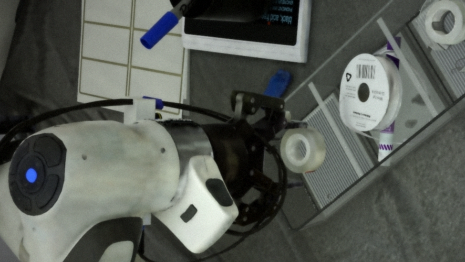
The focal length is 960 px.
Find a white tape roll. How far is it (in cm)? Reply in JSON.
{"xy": [309, 166], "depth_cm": 108.6}
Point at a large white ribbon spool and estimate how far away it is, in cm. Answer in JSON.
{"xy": [361, 90], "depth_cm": 103.2}
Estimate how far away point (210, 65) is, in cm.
120.2
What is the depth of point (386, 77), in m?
0.98
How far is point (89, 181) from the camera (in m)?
0.80
